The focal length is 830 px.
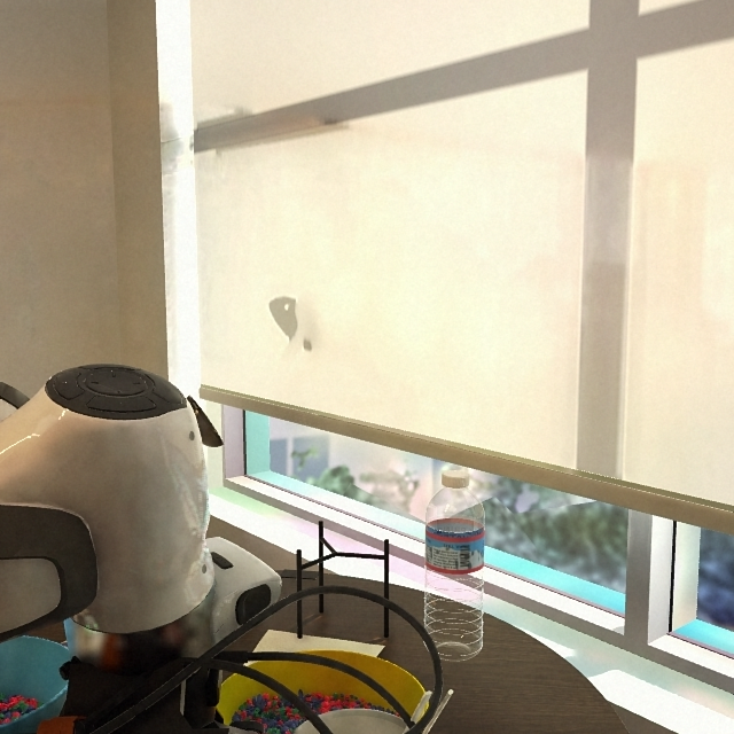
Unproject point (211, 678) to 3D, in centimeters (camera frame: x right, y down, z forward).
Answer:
(-9.6, 19.2, 51.4)

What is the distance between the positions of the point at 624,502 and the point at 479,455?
28.2 centimetres

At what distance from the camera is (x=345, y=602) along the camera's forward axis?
1.021m

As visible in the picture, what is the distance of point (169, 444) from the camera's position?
0.425m

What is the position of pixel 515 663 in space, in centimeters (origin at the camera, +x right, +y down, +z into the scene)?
(15.5, 30.9, 87.1)

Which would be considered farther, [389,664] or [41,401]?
[389,664]

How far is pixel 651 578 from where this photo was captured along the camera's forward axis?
1267mm

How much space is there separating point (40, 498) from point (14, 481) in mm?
15

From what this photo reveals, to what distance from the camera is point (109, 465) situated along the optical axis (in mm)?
411

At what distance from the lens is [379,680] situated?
0.733m

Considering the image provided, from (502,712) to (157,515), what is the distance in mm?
486

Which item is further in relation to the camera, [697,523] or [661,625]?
[661,625]

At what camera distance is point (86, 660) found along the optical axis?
0.467 meters

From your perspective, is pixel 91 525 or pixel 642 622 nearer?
pixel 91 525

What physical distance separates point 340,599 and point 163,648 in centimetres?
58.8

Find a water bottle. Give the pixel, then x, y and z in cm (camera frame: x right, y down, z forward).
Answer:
(455, 522), at (9.0, 15.8, 84.6)

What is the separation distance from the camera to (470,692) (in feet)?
2.670

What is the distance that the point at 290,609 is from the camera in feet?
3.285
